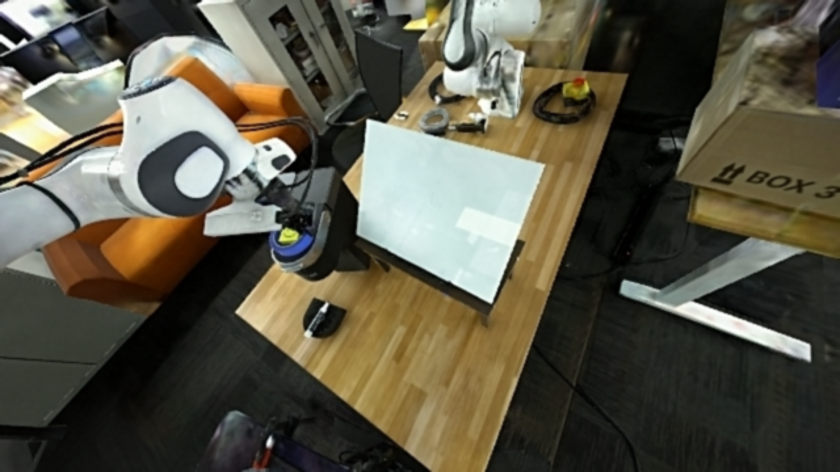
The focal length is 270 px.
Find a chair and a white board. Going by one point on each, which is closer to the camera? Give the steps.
Chair: at (381, 83), depth ~ 145.1 cm
White board: at (470, 215), depth ~ 53.9 cm
Depths: 53.9 < 145.1
Closer: white board
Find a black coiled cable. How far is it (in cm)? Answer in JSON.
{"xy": [456, 97], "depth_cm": 126.0}
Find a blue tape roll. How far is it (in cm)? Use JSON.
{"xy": [274, 243], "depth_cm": 61.5}
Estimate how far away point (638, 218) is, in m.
1.510
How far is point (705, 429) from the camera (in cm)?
106.3
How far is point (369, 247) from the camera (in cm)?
72.0
